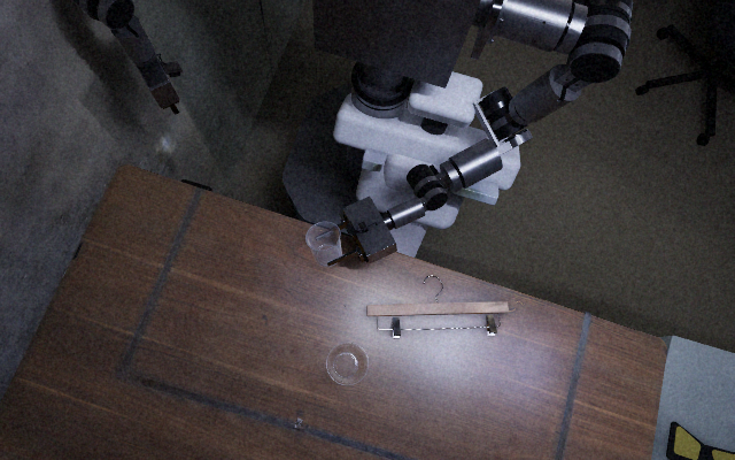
[INFO] depth of the clear measuring cup seen at (320, 254) (meters): 1.19
[INFO] closest between the wooden bar seen at (408, 311) and pixel (648, 199): wooden bar seen at (408, 311)
[INFO] straight-line distance the wooden bar seen at (408, 311) to the clear container seen at (343, 360) (meters): 0.20
[INFO] the clear container seen at (343, 360) distance from viewpoint (meters): 1.25
[INFO] pixel (196, 139) distance from lens (meters): 1.78
[INFO] distance to pixel (730, 51) minus distance to pixel (201, 271) (meters): 0.79
